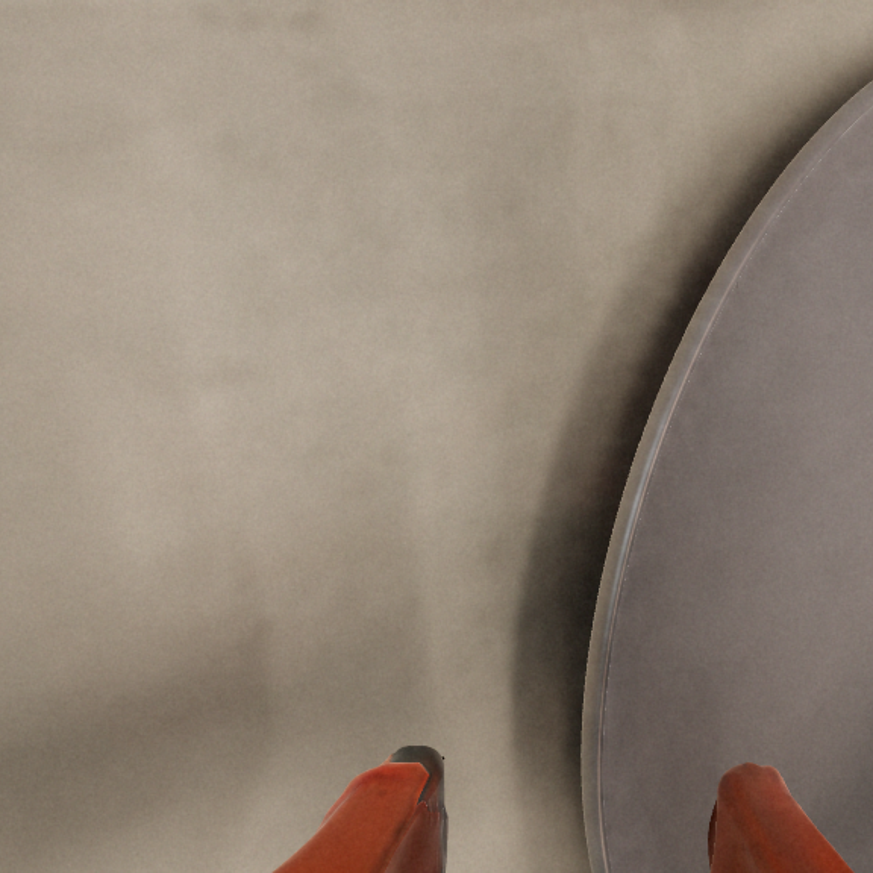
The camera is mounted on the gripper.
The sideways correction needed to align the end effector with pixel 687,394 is 2.1cm to the right.
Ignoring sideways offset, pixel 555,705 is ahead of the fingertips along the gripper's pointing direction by 5.6cm.
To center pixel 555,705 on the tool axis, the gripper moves 0.5cm to the left and 1.6cm down.
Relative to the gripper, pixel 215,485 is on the left.
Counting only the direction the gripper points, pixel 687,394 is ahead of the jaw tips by 7.1cm.
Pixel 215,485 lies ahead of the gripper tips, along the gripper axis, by 1.3cm.
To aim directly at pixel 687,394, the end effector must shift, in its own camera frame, up.
